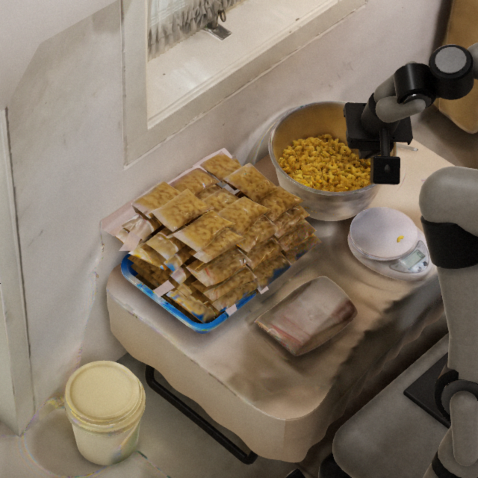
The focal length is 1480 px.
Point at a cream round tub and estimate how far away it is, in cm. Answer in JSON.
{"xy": [98, 382], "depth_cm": 236.7}
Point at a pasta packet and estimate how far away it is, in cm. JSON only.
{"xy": [173, 213], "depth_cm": 225.5}
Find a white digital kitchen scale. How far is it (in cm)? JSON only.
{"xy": [366, 243], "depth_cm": 239.1}
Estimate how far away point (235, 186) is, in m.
2.334
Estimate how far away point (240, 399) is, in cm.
222.1
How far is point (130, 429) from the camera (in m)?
2.353
